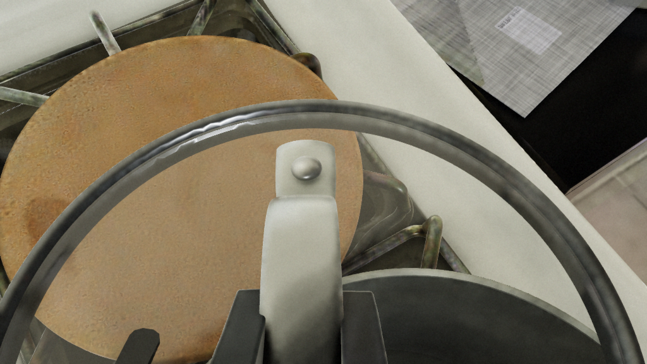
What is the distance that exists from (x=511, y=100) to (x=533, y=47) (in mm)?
77

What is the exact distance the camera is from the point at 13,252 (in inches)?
9.90

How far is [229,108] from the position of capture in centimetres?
28.9

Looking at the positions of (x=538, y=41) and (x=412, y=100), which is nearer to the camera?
(x=412, y=100)

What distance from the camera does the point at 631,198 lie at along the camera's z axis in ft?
4.330

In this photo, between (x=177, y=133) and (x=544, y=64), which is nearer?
(x=177, y=133)

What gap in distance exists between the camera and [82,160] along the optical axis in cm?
27.4

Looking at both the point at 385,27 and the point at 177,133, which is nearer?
the point at 177,133

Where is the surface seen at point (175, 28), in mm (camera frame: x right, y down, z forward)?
(-102, -105, 372)

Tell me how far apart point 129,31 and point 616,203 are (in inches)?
50.23

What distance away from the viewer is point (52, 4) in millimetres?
379

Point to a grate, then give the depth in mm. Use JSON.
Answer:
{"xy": [102, 28], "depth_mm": 326}

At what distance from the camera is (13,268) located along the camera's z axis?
0.813 feet

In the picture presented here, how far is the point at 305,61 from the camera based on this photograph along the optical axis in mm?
321

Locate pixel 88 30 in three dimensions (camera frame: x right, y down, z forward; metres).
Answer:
(-0.162, -0.104, 0.374)

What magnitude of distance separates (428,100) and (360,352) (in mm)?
268

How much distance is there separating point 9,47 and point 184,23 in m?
0.118

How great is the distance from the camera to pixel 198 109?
0.946ft
